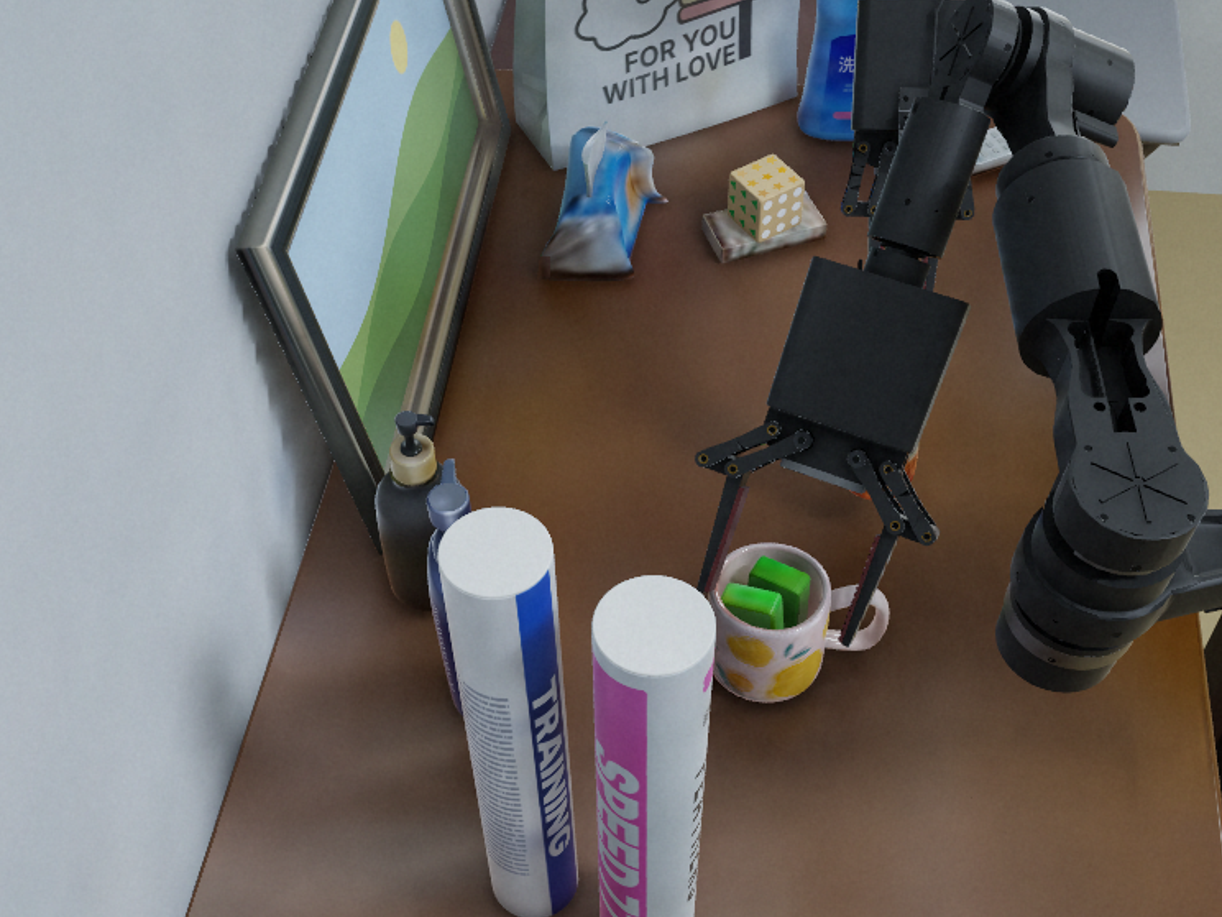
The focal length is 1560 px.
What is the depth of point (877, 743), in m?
1.268
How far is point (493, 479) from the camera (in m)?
1.464
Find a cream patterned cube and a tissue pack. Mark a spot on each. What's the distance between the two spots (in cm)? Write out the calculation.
Cream patterned cube: at (754, 199), depth ≈ 158.7 cm
Tissue pack: at (585, 237), depth ≈ 159.3 cm
Difference across the image ≈ 17.6 cm
Depth difference = 159.3 - 158.7 = 0.6 cm
Total distance = √(difference across the image² + depth difference²) = √(17.6² + 0.6²) = 17.6 cm
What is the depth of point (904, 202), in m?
0.911
